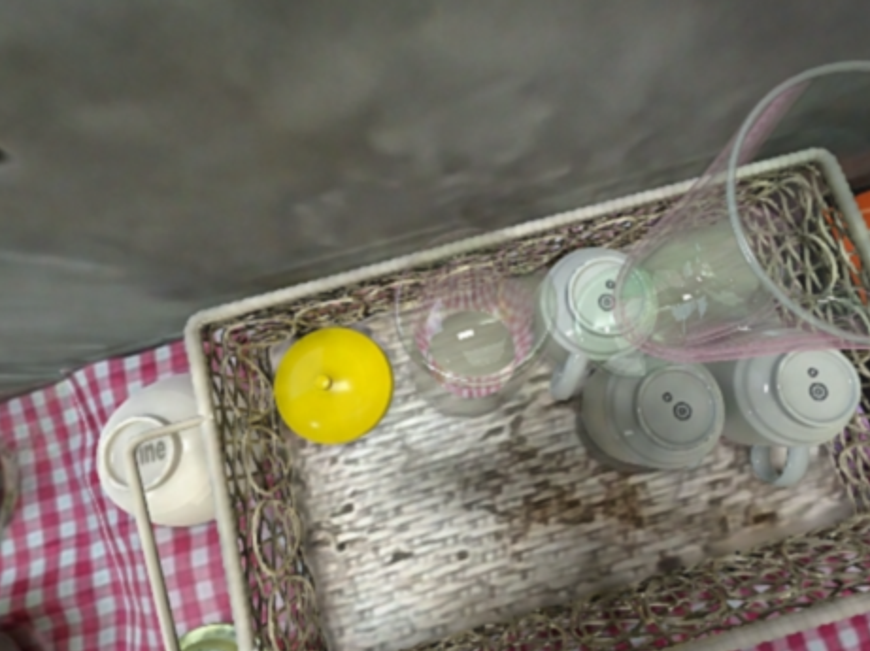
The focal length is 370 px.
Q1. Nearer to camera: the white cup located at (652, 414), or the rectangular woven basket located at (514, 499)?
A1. white cup

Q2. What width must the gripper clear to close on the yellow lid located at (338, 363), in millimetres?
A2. 87

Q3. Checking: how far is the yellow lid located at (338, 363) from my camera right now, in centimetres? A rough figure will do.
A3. 26

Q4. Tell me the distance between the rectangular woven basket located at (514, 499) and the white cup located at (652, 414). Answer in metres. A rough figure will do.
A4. 0.11

